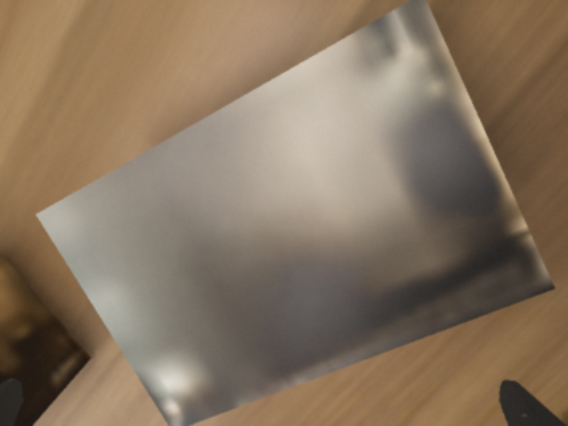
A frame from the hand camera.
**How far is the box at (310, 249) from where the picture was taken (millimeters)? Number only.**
157

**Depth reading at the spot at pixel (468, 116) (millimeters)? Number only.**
139

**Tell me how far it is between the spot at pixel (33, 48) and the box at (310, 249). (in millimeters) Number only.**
193

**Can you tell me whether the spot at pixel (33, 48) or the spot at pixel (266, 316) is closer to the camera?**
spot at pixel (266, 316)

